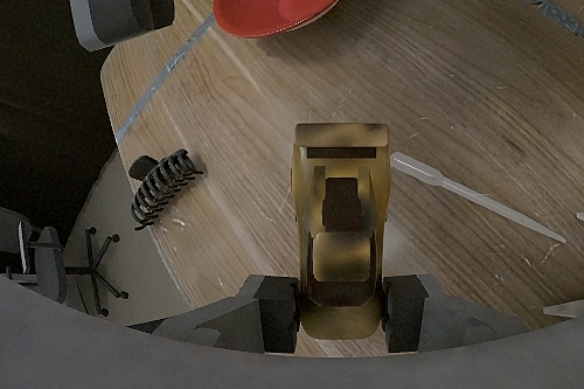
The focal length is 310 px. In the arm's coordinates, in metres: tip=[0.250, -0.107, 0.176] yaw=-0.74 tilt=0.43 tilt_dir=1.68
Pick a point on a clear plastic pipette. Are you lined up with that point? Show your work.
Clear plastic pipette: at (402, 165)
Going straight down, the gripper lands at: (399, 253)
Offset right in the picture ~ 0.004 m
Offset up in the picture ~ 0.065 m
Picture right, in the arm's axes = (cos(yaw), sin(yaw)) = (cos(-0.74), sin(-0.74)) = (0.738, -0.674)
Picture up, in the arm's axes = (-sin(yaw), cos(yaw)) = (0.674, 0.738)
Move = offset right * picture right + offset up * picture up = 0.004 * (0.738, -0.674) + 0.065 * (0.674, 0.738) = (0.047, 0.045) m
New position = tip + move = (0.250, -0.107) + (0.047, 0.045) = (0.297, -0.062) m
Length of the move = sqrt(0.047**2 + 0.045**2) = 0.065 m
Lined up (within 0.02 m)? 0.065 >= 0.02, so no
